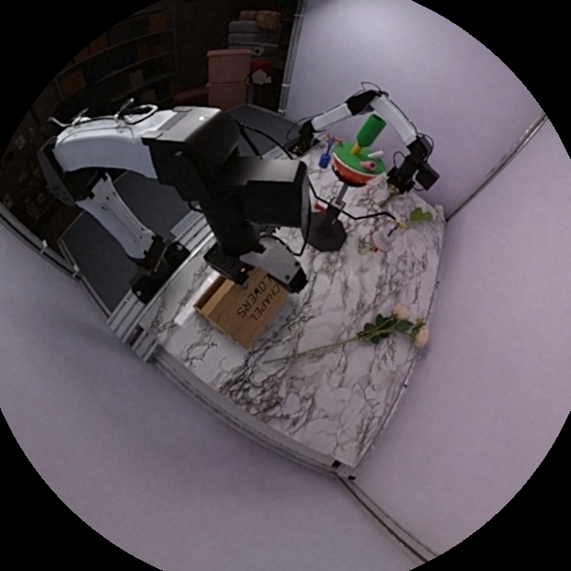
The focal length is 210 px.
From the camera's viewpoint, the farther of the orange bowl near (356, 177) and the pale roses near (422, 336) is the pale roses.
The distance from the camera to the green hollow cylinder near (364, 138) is 336 millimetres.
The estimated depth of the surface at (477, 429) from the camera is 221 millimetres.
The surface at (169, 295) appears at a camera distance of 514 millimetres.
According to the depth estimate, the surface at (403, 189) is 638 millimetres from the camera.
